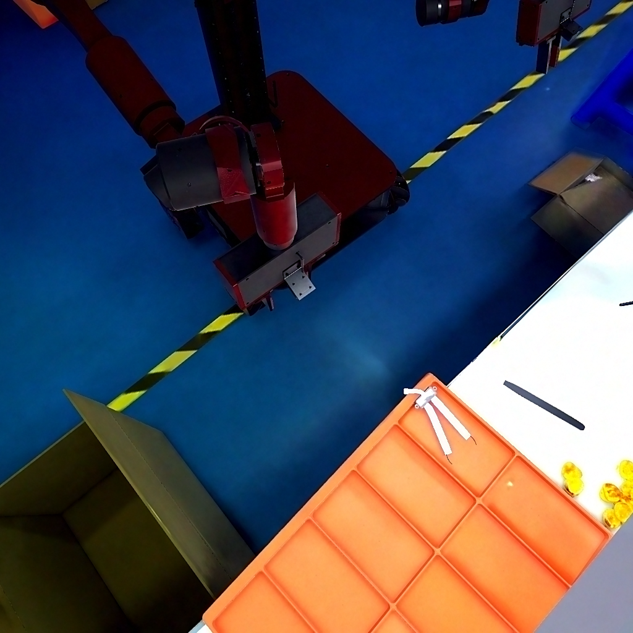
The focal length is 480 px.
(1) Which lies at a shorter distance from the camera: the blue stool at 600,98 or the black narrow utensil at 535,398? Reply in plain English.
Solution: The black narrow utensil sits closer.
(2) Please compare the point at 294,44 and the point at 123,385 and say which is nearer to the camera. Reply in plain English.
Solution: It's the point at 123,385.
(3) depth of the point at 250,415
Reply in plain English.
Solution: Around 1.56m.
(4) quick q: the point at 278,395 under 0.97m from the cam? Answer yes or no.
Solution: No
(5) What's the distance from my viewpoint to the point at 293,335? Reply in plain English.
Solution: I'd estimate 1.66m.
(6) Distance of the point at 163,222 from camera < 4m? Answer yes or no.
Solution: Yes
(7) distance from camera to the point at 424,397? Reply in plain English.
Solution: Maybe 0.80m.
